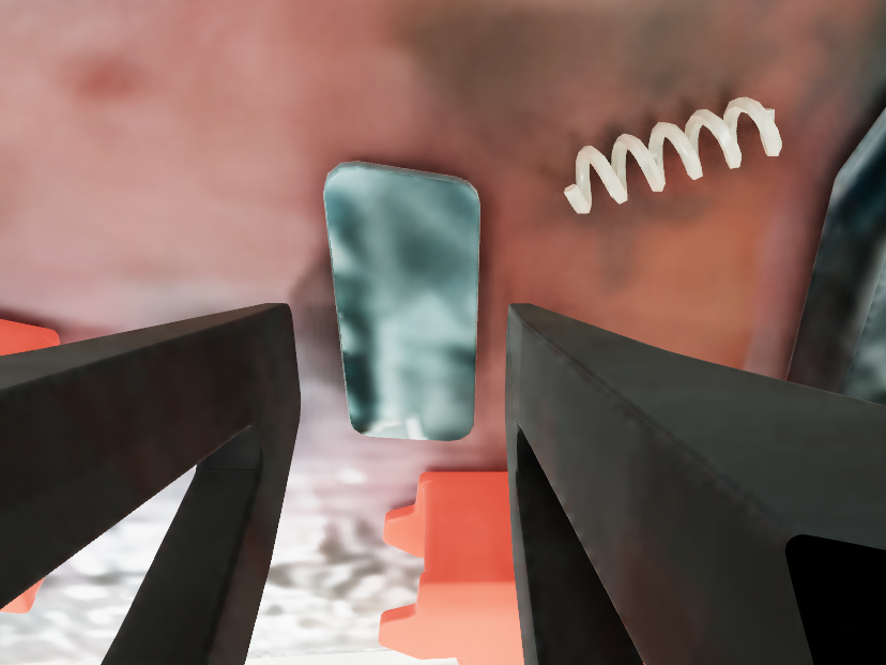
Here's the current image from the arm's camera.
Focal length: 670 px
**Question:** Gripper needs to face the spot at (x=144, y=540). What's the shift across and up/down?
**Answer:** Left 40 millimetres and down 37 millimetres

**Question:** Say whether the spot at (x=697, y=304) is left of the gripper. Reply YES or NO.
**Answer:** NO

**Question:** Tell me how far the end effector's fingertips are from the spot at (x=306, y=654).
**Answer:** 76 millimetres

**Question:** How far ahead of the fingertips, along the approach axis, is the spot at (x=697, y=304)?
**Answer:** 7 millimetres

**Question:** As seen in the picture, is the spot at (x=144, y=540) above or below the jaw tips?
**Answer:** Below

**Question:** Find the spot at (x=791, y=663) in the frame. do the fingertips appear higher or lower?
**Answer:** Higher

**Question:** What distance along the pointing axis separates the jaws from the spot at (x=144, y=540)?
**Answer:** 9 millimetres

